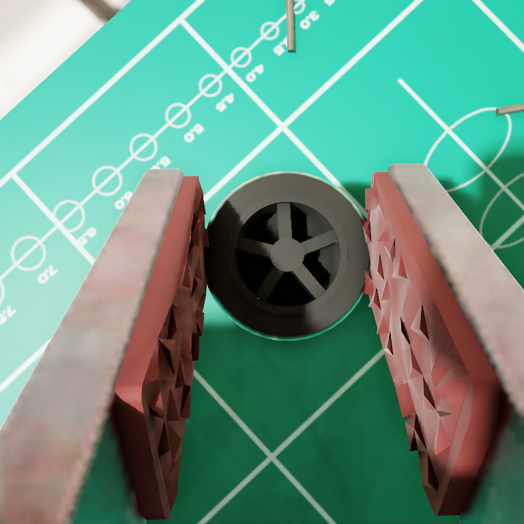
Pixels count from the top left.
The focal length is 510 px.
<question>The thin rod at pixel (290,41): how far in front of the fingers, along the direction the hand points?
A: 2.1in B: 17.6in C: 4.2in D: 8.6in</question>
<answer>A</answer>
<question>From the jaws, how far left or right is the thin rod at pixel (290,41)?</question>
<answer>right: 0.1in</answer>
